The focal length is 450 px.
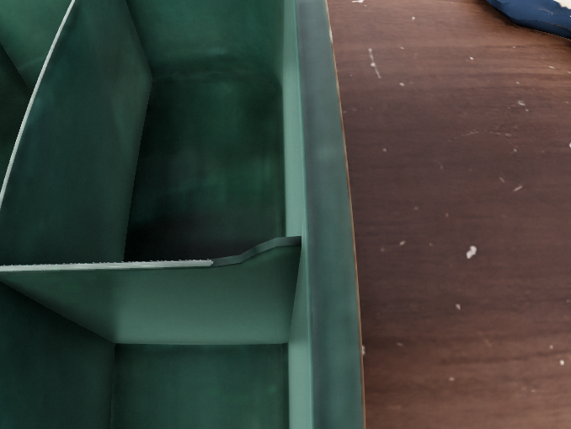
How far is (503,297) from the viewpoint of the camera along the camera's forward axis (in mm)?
133

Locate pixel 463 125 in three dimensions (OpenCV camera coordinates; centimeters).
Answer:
(6.9, -3.5, 16.4)

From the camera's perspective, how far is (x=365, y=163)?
15.7cm

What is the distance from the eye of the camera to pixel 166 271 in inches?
2.78

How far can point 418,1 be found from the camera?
0.654 feet

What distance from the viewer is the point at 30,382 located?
3.16 inches

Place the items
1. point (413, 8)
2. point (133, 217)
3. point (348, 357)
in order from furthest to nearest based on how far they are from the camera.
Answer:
point (413, 8), point (133, 217), point (348, 357)

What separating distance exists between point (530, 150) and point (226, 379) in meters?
0.14

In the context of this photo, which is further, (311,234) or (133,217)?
(133,217)

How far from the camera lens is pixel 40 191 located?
0.09 meters

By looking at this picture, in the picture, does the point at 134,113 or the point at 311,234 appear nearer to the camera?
the point at 311,234

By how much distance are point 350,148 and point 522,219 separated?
0.07 m

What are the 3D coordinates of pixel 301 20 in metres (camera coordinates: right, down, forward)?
(0.003, -0.032, 0.070)

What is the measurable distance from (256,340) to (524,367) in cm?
8.4

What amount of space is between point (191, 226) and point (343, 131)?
9.4 cm

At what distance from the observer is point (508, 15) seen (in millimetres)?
186

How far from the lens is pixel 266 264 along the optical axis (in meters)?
0.07

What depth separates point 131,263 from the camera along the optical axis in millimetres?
70

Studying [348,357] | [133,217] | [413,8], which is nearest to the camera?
[348,357]

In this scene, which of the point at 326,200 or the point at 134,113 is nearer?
the point at 326,200

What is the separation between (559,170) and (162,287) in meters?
0.15

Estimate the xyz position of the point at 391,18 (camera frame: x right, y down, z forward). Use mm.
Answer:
(49, -92, 193)

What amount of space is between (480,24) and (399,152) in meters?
0.09
